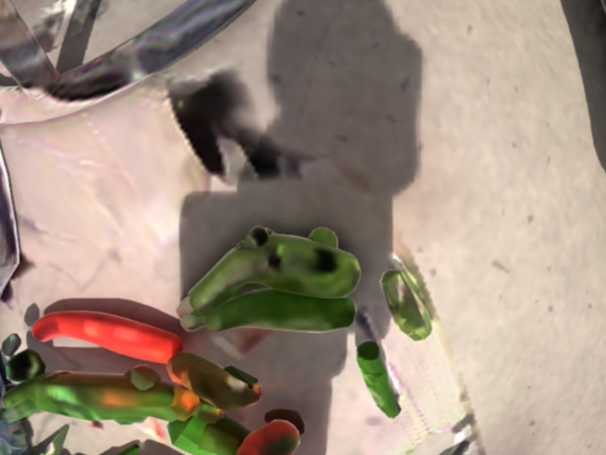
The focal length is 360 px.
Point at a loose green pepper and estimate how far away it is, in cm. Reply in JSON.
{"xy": [275, 252], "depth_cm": 14.5}
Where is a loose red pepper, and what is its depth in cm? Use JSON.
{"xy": [285, 424], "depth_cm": 12.2}
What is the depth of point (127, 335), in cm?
14.9
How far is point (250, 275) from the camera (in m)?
0.147
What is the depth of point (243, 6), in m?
0.162
